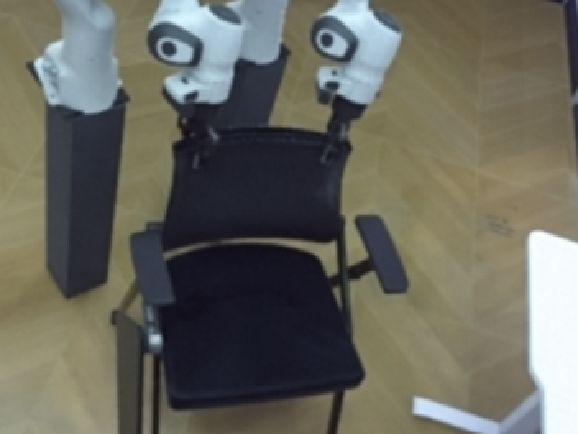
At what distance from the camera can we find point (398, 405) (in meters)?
2.23

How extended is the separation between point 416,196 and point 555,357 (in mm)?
1375

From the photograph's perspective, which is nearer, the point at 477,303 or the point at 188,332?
the point at 188,332

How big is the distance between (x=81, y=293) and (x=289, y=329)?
79.1 cm

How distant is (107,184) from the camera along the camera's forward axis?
1.88m

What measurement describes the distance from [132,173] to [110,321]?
0.64 meters

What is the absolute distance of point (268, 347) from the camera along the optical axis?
5.486 feet

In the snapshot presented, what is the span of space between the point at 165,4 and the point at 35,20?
1.80 m

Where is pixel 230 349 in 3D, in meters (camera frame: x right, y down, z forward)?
(-0.134, 0.301, 1.645)

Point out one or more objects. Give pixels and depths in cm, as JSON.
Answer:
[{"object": "black chair", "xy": [224, 329], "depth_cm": 167.3}]

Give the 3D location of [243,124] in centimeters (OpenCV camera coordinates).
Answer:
(-13.0, -26.4, 207.8)

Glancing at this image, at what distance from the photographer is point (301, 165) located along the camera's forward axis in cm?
169.1

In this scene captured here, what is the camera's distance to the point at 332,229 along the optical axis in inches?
70.00

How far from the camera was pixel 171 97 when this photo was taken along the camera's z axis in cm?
144.9

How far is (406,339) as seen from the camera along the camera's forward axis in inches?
94.32

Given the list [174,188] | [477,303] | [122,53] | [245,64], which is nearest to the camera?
[174,188]

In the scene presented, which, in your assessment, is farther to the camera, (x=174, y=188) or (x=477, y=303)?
(x=477, y=303)

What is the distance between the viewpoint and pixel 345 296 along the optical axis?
5.870 feet
